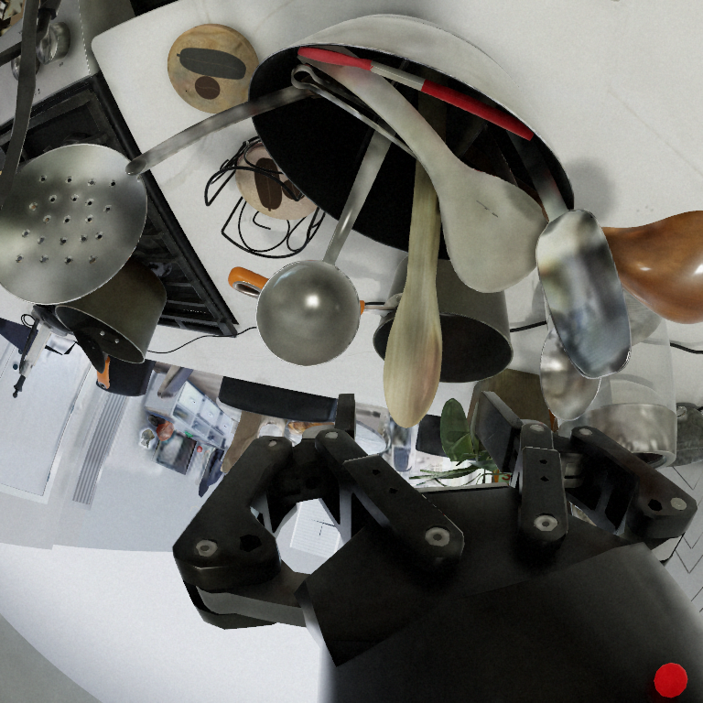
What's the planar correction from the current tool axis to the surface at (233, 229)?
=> 19.2 cm left / 10.6 cm up
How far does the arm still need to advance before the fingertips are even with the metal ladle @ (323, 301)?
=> 11.2 cm
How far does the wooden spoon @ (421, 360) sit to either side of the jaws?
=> 1.6 cm right
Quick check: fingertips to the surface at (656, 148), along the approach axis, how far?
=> 10.8 cm
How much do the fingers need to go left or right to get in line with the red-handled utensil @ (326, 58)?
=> 4.3 cm left
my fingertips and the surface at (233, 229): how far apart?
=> 41.5 cm
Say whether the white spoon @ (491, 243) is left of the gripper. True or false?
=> false
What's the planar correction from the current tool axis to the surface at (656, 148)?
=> 25.9 cm right / 19.6 cm up
